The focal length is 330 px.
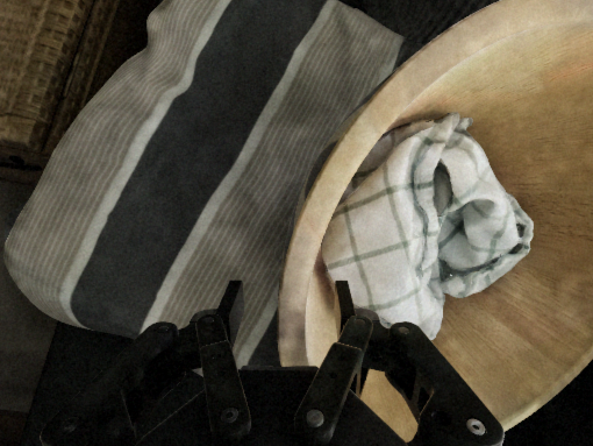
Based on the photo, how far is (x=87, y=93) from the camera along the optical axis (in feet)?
1.91

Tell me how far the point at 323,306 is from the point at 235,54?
224 mm

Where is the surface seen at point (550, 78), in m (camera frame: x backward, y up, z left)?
(-0.211, 0.092, -0.164)

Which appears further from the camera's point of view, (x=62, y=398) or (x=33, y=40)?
(x=33, y=40)

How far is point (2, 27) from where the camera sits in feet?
1.69

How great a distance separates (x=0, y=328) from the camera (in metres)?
0.82

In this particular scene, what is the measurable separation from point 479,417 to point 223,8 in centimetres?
33.8

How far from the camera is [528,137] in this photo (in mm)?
266

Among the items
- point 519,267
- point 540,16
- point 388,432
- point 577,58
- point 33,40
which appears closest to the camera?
point 388,432

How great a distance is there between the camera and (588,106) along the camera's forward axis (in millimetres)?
221

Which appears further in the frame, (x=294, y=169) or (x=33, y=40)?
(x=33, y=40)

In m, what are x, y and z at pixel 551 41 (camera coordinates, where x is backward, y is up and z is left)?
(-0.174, 0.095, -0.135)

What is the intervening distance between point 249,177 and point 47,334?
33.14 inches

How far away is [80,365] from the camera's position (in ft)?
1.28

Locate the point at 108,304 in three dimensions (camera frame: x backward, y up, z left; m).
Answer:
(-0.294, -0.074, 0.167)

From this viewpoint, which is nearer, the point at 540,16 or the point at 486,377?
the point at 540,16

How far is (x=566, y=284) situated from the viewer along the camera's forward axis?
0.28 meters

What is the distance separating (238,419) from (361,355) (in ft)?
0.17

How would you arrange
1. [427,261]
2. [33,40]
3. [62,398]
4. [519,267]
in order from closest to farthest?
[427,261]
[519,267]
[62,398]
[33,40]

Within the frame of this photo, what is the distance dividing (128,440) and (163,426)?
0.01 m

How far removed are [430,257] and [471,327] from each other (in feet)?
0.36

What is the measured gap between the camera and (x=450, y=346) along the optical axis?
0.31 meters

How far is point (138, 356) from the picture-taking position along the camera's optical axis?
126mm
